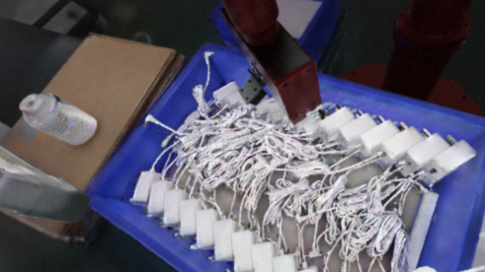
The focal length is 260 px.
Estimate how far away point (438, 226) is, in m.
0.36
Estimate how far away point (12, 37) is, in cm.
87.8
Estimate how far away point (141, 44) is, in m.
0.61
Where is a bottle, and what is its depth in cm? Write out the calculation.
Location: (62, 114)
Edge pixels: (52, 135), (68, 102)
Size in the image = √((68 − 52)² + (135 − 102)²) = 37 px
True size ≈ 6.5 cm
Distance from the camera = focal length × true size / size in the image = 260 × 6.5 / 37 = 45.7 cm
